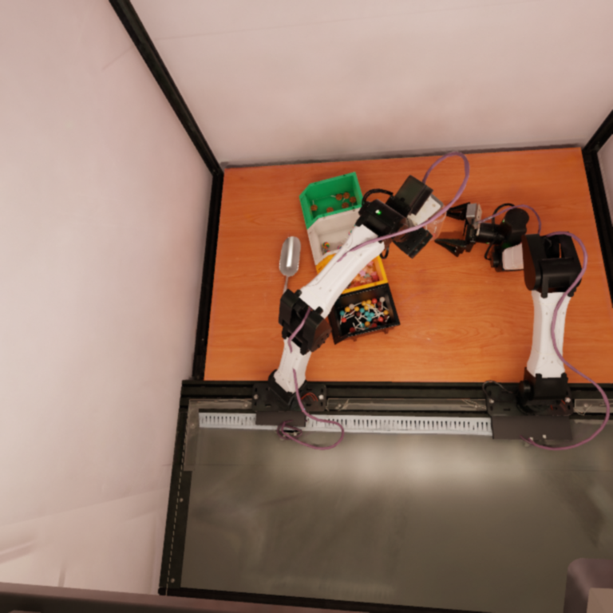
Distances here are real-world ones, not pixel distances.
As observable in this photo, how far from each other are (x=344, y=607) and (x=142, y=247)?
975 millimetres

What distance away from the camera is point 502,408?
1.074 metres

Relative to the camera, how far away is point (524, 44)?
1.006 metres

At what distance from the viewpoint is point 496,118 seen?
1238mm

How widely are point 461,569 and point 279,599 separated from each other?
0.437 metres

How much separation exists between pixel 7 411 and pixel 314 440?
710 millimetres

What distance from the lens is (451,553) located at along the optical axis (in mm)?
1015

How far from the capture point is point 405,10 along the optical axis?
36.78 inches

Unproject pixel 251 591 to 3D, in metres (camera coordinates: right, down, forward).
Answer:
(-0.134, 0.698, 1.047)

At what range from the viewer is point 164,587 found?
1.073 metres

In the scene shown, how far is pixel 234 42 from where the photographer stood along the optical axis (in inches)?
40.21

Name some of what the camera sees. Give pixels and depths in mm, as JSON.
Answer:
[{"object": "green bin", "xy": [337, 183], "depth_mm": 1292}, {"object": "orange bin", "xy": [382, 279], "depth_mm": 1171}, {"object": "black bin", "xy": [341, 304], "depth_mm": 1207}, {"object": "white bin", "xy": [346, 223], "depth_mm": 1276}, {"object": "silver metal scoop", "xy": [290, 260], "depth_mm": 1285}]

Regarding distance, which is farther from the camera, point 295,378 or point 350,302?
point 350,302

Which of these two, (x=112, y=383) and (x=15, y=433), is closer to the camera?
(x=15, y=433)

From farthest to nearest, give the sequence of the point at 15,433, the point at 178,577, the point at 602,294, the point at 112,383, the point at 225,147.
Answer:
the point at 225,147 → the point at 602,294 → the point at 178,577 → the point at 112,383 → the point at 15,433

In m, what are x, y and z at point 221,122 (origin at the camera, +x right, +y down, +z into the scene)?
(-0.254, -0.551, 1.282)

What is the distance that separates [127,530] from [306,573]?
17.15 inches

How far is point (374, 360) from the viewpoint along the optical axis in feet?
3.850
